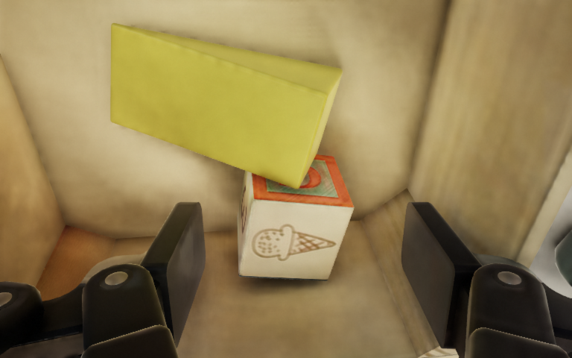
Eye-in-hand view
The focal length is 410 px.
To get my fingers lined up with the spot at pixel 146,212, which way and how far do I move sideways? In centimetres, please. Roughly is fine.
left: 5 centimetres
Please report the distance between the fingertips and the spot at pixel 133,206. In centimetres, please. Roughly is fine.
6 centimetres
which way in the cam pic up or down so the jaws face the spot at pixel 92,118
up
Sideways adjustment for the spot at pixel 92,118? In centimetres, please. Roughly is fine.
left: 6 centimetres
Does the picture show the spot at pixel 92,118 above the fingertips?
yes
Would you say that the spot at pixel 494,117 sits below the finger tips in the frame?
no
